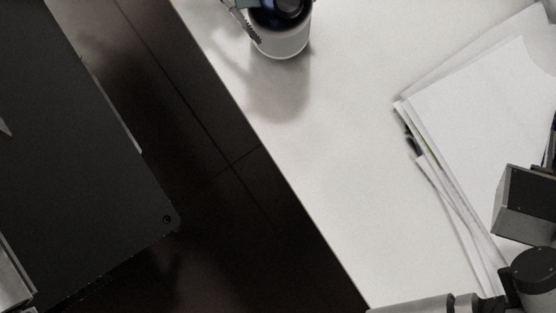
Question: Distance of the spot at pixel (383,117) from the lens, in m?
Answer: 1.69 m

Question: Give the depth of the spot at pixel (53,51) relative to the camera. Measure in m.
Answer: 2.07 m

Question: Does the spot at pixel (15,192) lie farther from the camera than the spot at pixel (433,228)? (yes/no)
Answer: yes

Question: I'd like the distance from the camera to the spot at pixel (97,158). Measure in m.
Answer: 2.05 m

